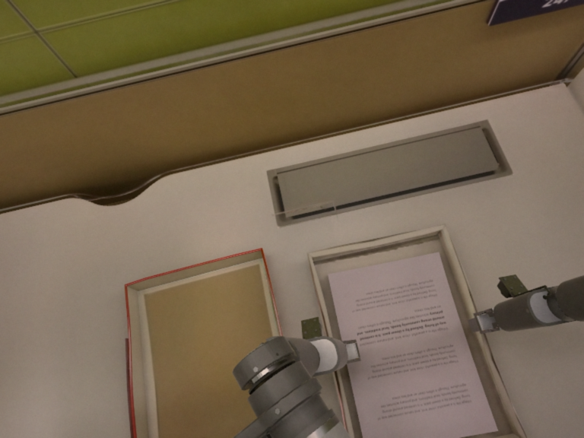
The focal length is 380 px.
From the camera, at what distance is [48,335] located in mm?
767

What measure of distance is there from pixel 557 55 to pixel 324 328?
0.74 metres

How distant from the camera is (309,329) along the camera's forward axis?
0.55 m

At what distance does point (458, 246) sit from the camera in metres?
0.74

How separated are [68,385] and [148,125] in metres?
0.52

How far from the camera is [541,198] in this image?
75.9 cm

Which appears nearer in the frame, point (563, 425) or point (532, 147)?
point (563, 425)

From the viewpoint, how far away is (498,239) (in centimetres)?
73.9

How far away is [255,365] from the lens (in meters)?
0.32

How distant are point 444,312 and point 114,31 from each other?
717 mm

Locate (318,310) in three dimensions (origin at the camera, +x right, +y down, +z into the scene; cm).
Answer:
(5.2, 17.5, 72.7)

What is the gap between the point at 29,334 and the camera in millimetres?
772

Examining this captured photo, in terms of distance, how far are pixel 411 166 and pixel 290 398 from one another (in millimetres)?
625

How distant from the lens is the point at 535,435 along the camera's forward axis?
62.0 cm

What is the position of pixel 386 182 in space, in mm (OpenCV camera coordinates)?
(200, -78, 804)

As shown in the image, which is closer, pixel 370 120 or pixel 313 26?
pixel 313 26

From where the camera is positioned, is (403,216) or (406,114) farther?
(406,114)

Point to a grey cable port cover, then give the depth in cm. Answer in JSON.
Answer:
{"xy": [334, 211], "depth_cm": 79.5}
